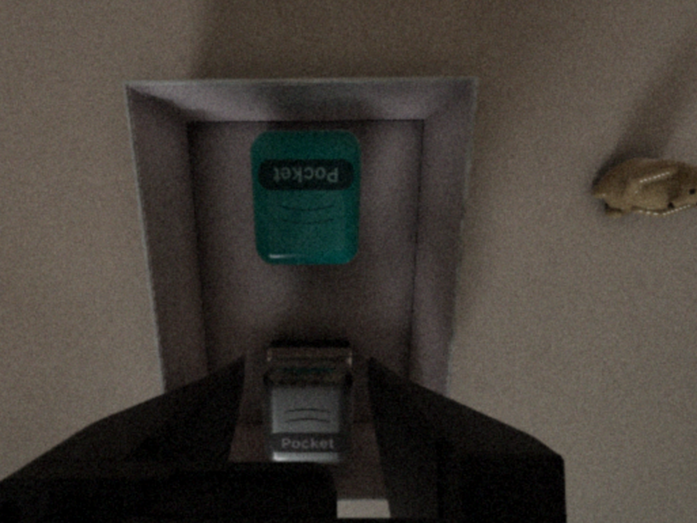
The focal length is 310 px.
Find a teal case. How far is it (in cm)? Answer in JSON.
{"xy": [292, 189], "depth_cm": 10.9}
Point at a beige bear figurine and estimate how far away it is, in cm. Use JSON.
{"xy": [636, 190], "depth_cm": 13.1}
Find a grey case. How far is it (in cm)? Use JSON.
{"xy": [319, 385], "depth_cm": 12.6}
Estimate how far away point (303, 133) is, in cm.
10.7
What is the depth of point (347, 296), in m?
0.159
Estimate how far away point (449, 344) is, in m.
0.117
